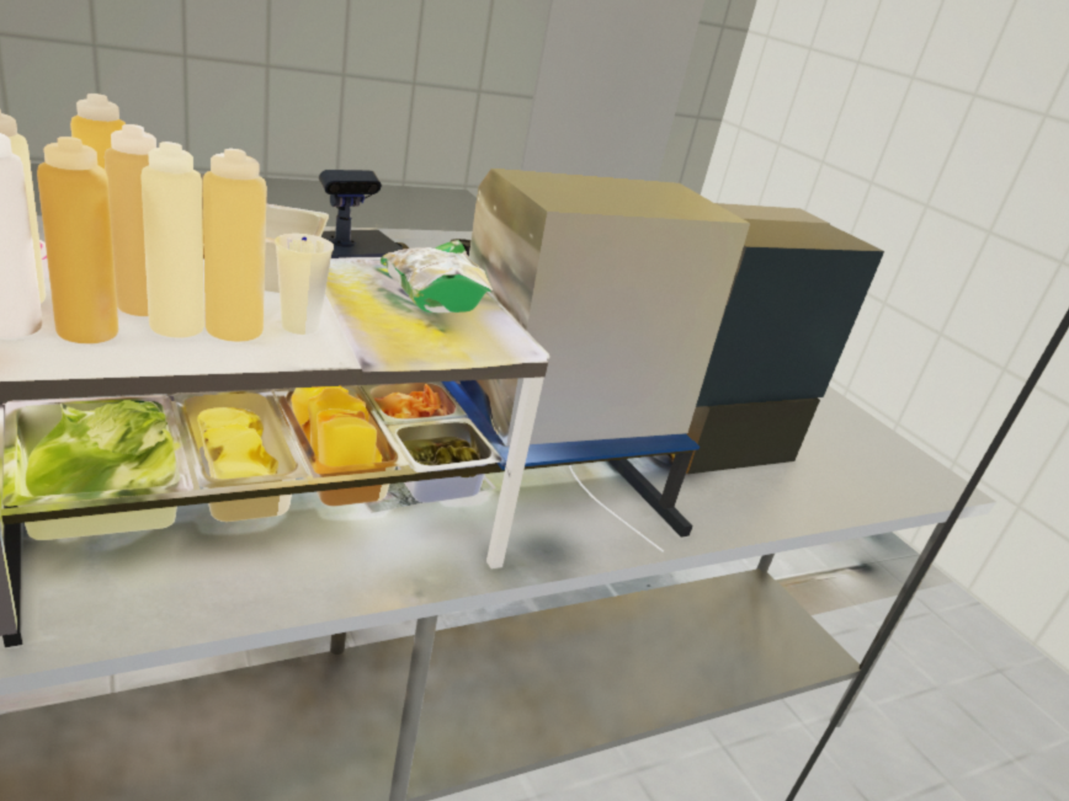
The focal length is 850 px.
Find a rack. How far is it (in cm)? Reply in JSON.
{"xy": [187, 362], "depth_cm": 124.4}
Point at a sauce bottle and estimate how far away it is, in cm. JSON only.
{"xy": [228, 289], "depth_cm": 127.5}
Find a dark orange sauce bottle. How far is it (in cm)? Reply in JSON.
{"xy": [76, 315], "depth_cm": 120.3}
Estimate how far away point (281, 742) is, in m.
2.100
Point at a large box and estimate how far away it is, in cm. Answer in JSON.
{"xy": [628, 306], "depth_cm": 162.6}
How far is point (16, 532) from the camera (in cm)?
151.1
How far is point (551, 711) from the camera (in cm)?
234.4
